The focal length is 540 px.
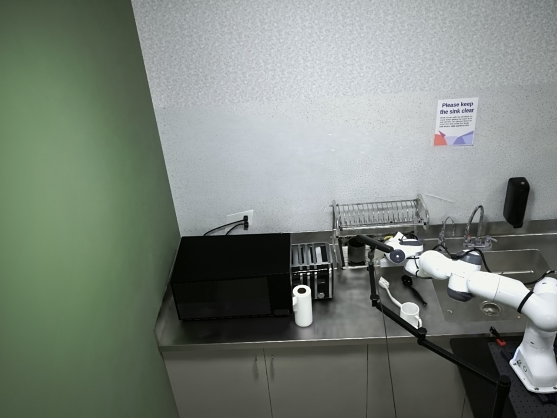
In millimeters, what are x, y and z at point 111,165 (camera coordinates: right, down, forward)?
(-649, -170, 2110)

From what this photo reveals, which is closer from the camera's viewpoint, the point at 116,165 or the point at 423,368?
the point at 116,165

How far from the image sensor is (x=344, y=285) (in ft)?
9.376

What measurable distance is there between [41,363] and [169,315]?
1273 mm

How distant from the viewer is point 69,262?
1.705 m

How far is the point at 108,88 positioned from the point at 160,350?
4.113 ft

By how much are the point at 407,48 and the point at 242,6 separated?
31.30 inches

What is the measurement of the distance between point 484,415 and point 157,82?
2075 millimetres

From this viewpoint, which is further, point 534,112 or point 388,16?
point 534,112

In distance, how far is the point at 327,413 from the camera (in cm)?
288.1

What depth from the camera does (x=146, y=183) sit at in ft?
8.408

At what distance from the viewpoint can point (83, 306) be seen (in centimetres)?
179.3

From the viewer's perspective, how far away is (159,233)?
2.724 meters

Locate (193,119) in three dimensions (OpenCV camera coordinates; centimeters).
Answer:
(-43.3, -45.8, 277.1)

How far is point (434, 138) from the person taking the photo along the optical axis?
9.185 feet

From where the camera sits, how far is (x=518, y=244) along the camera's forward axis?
3044 millimetres
